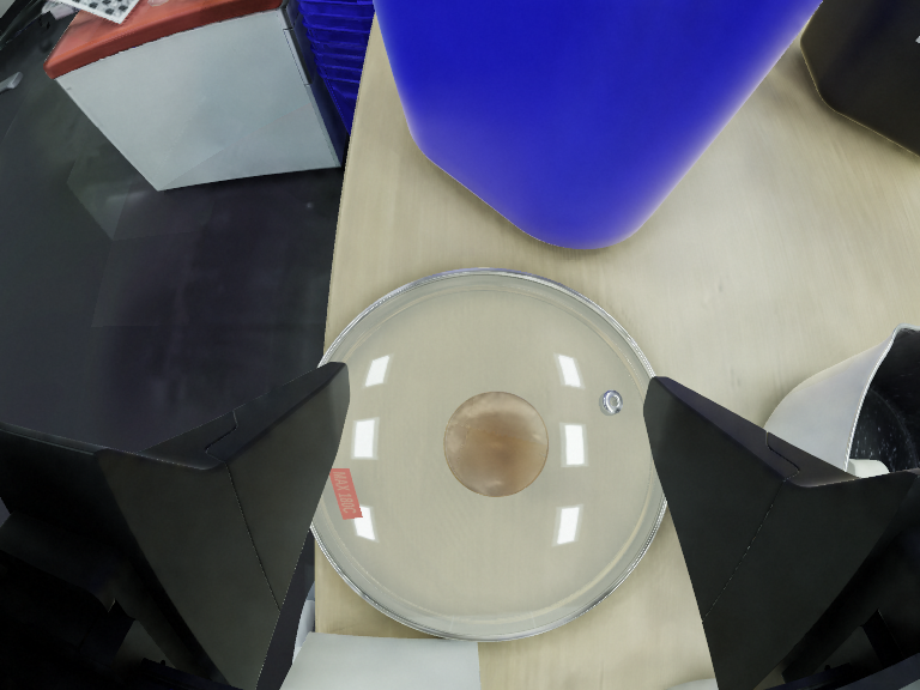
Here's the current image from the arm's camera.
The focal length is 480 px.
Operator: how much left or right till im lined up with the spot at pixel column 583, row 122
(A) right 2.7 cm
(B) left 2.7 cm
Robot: A
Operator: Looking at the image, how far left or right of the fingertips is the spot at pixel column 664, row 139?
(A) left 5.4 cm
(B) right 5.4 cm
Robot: B
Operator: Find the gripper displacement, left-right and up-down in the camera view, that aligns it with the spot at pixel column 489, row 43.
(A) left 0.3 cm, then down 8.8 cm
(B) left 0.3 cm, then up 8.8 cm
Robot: B
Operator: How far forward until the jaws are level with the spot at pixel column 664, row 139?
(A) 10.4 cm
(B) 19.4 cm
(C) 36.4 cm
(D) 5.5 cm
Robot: D
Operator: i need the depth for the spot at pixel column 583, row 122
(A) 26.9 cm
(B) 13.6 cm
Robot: B
